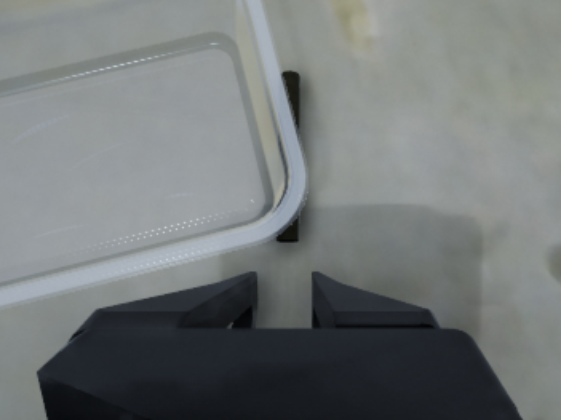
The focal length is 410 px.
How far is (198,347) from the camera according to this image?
0.221 feet

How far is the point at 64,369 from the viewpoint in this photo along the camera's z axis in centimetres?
6.4

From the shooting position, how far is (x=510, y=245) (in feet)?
0.545

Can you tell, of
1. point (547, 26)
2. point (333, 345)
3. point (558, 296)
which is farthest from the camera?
point (547, 26)

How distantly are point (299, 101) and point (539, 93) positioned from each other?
109 mm

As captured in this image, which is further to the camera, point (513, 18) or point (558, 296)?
point (513, 18)

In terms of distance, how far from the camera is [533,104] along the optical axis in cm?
17.7

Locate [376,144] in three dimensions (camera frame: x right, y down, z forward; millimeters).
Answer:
(43, -29, 179)

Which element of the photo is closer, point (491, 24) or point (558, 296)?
point (558, 296)

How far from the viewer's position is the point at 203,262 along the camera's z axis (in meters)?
0.175

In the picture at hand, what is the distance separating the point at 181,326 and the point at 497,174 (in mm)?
154

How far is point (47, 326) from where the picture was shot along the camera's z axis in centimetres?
17.5

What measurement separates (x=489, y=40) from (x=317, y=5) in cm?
8.3

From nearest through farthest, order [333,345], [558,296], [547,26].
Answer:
[333,345] → [558,296] → [547,26]

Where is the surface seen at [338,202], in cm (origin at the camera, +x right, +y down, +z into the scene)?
(2.5, -0.3, 17.6)

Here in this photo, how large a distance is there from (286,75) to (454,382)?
150mm

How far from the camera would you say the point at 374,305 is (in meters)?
0.079

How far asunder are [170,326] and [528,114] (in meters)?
0.179

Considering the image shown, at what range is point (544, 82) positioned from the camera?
0.588 feet

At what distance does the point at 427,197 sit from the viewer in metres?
0.173

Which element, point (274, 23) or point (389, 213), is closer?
point (389, 213)

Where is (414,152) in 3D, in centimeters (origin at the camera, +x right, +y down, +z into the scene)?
(6.0, -2.5, 17.7)

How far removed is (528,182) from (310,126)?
0.098 meters
